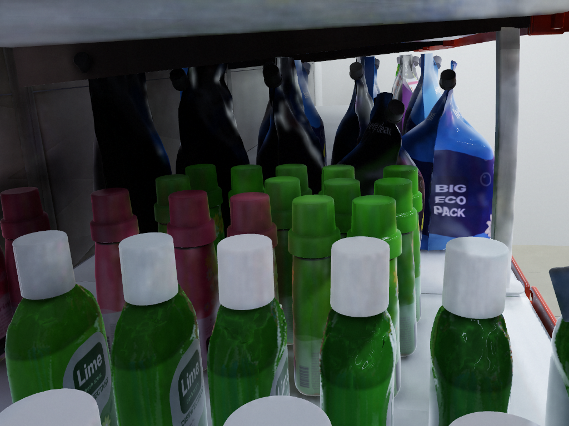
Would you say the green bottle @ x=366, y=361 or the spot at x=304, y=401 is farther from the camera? The green bottle @ x=366, y=361.
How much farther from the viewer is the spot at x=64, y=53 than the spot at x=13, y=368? 0.317 meters.
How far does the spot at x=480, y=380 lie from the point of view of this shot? 0.248 meters.
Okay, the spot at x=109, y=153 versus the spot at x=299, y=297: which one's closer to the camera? The spot at x=299, y=297.
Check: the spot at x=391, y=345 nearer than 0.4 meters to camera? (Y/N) Y.
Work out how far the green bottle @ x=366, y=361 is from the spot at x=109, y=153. 0.490 meters.
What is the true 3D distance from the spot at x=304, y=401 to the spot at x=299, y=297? 0.272 meters.
